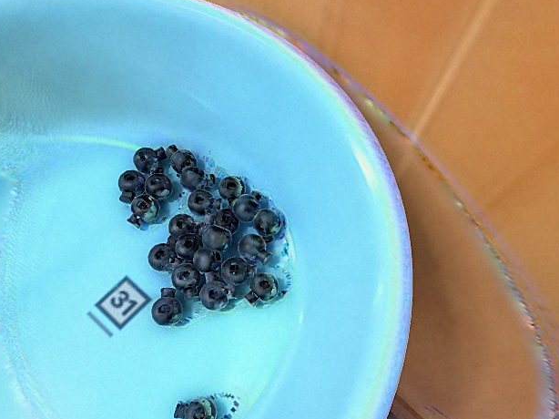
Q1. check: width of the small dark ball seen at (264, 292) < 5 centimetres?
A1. yes

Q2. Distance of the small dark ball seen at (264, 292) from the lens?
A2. 25.6 centimetres

